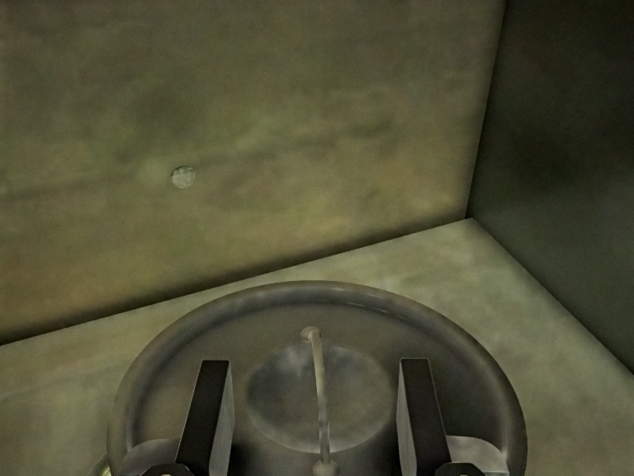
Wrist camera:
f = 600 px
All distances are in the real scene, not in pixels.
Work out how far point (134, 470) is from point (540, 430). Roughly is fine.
It's about 18 centimetres.
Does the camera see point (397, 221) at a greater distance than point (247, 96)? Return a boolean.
True
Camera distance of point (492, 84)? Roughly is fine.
Around 31 centimetres.
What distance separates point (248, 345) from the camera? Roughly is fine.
Roughly 20 centimetres from the viewpoint.
